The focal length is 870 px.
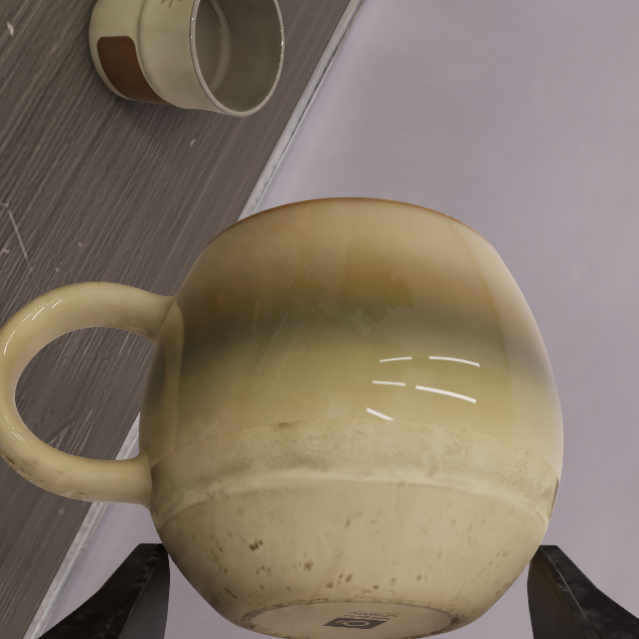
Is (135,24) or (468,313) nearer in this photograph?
(468,313)

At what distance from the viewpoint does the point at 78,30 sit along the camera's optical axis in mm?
476

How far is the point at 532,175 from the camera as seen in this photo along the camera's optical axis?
1.893 ft

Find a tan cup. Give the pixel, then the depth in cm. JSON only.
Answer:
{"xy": [407, 503], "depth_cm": 16.8}

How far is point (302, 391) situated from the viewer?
0.559 feet

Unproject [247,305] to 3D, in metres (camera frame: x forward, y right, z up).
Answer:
(0.184, -0.015, 0.003)

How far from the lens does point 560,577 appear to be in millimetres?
189

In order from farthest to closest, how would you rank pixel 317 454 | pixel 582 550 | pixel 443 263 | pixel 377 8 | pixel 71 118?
pixel 377 8, pixel 71 118, pixel 582 550, pixel 443 263, pixel 317 454

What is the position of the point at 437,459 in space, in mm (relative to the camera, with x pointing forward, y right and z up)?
(169, 23, -27)

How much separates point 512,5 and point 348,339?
0.57m

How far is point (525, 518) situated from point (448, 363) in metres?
0.04

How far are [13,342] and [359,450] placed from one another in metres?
0.09

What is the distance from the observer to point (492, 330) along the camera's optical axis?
18.5 centimetres

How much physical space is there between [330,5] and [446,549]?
0.57 metres

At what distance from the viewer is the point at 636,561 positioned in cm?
43.0

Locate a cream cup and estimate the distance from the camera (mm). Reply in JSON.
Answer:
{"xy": [202, 48], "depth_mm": 516}

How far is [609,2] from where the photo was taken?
2.054ft

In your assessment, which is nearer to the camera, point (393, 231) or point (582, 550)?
point (393, 231)

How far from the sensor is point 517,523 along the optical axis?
0.594 ft
